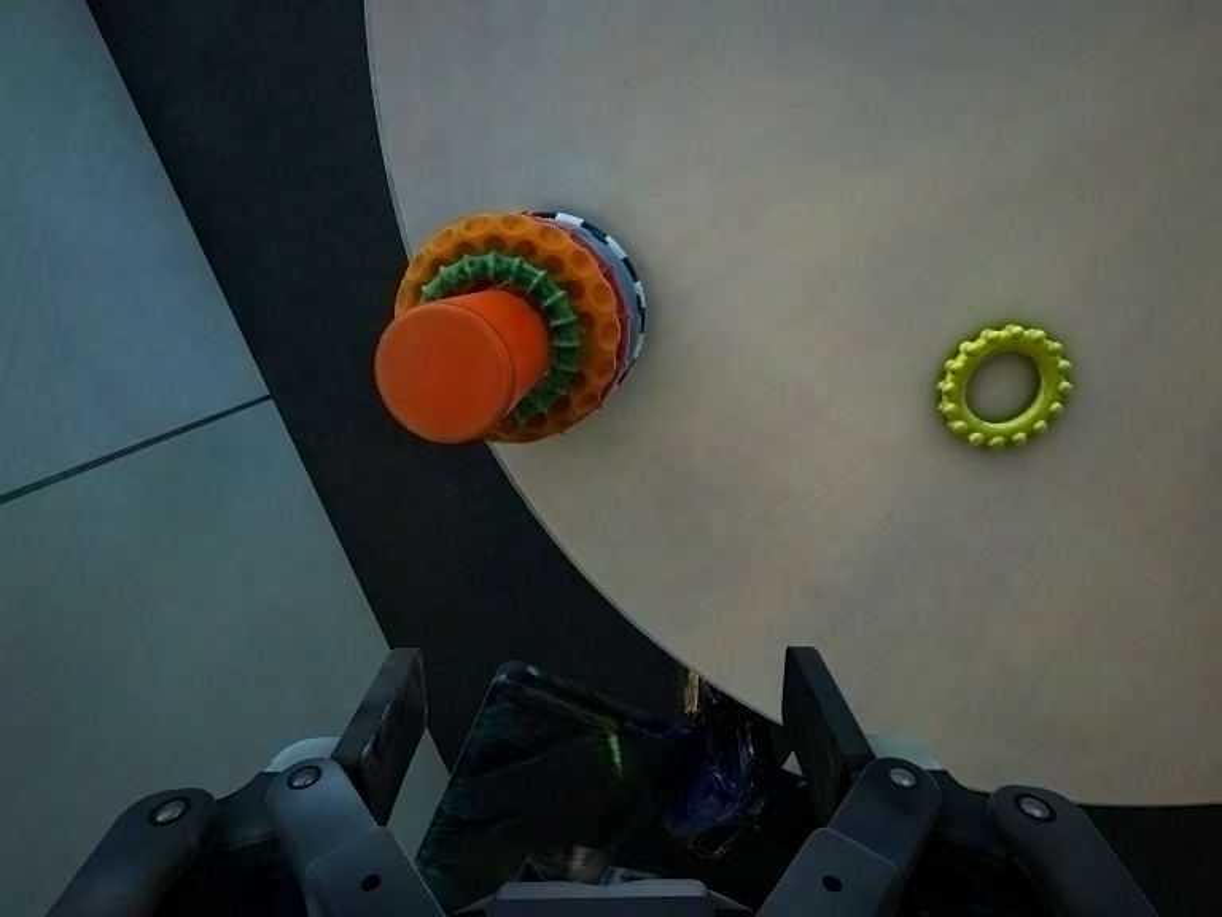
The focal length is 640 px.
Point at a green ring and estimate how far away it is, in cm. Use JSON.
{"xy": [537, 403], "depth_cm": 24.0}
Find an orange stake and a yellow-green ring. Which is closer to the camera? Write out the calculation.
Orange stake: pixel (447, 355), depth ≈ 17.6 cm
Yellow-green ring: pixel (1050, 386), depth ≈ 34.7 cm
Comparison: 17.6 < 34.7
Closer to the camera: orange stake
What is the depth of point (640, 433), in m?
0.380
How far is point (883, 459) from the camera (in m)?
0.375
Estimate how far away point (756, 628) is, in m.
0.415
